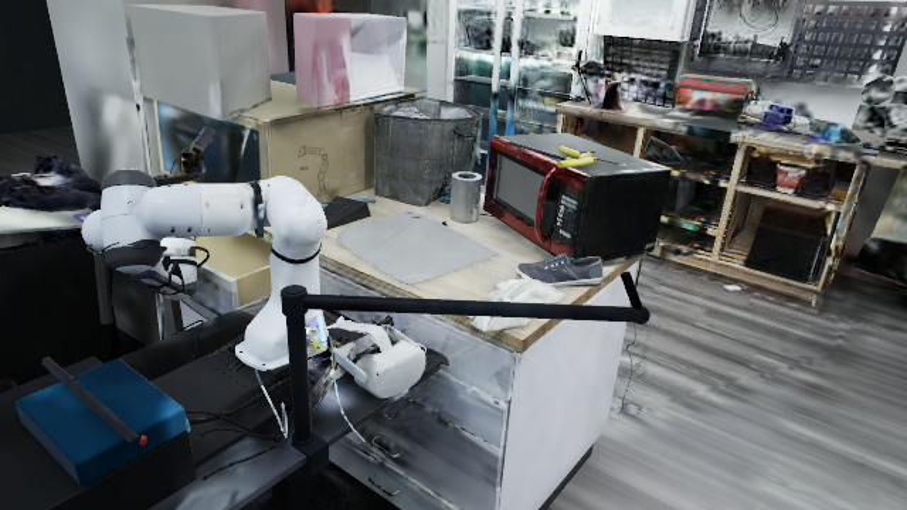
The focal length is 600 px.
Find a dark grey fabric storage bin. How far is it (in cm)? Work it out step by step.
Location: (445, 145)
Endpoints: (374, 152), (480, 152)
Apparent size = 480 - 374 = 106 px
Real size: about 39.4 cm
Depth = focal length * real size / apparent size = 600 * 39.4 / 106 = 223.0 cm
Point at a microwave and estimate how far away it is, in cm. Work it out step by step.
Location: (523, 187)
Endpoints: (486, 184), (662, 209)
Apparent size = sqrt((662 - 486)^2 + (209 - 184)^2) = 178 px
Real size: about 57.0 cm
Depth = focal length * real size / apparent size = 600 * 57.0 / 178 = 192.1 cm
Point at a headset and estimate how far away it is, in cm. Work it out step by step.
Location: (373, 370)
Endpoints: (328, 338), (420, 376)
Apparent size = sqrt((420 - 328)^2 + (376 - 338)^2) = 100 px
Real size: about 23.7 cm
Depth = focal length * real size / apparent size = 600 * 23.7 / 100 = 142.2 cm
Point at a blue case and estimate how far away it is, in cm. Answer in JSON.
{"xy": [85, 432], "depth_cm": 96.2}
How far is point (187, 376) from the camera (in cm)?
136.1
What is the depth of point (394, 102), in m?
2.283
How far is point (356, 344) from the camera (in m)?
1.445
